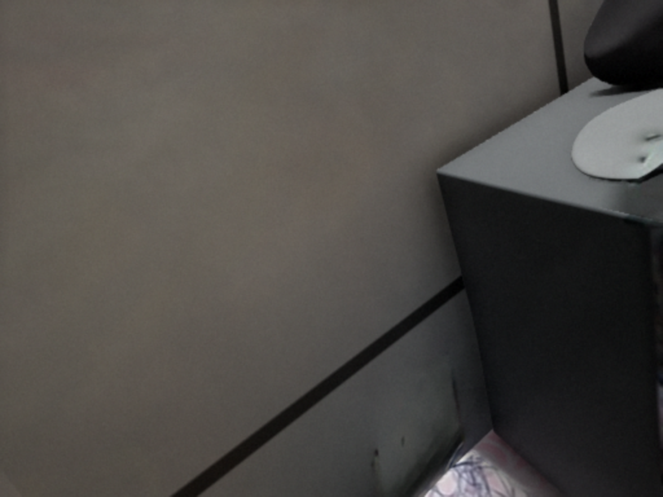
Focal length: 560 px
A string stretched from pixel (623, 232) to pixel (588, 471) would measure 12.0 cm.
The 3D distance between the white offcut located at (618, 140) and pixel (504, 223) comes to 5.1 cm.
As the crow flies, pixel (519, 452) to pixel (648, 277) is 15.5 cm.
